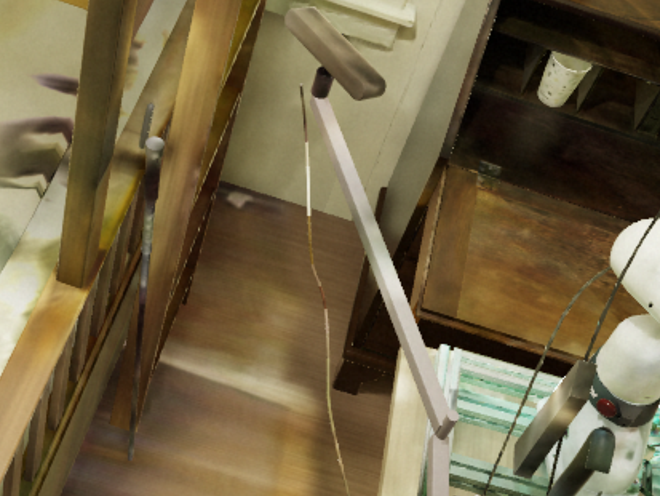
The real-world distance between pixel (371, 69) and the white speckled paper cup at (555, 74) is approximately 0.8 metres.
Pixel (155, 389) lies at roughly 2.7 metres from the camera.
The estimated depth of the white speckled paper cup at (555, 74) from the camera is 2.3 metres.
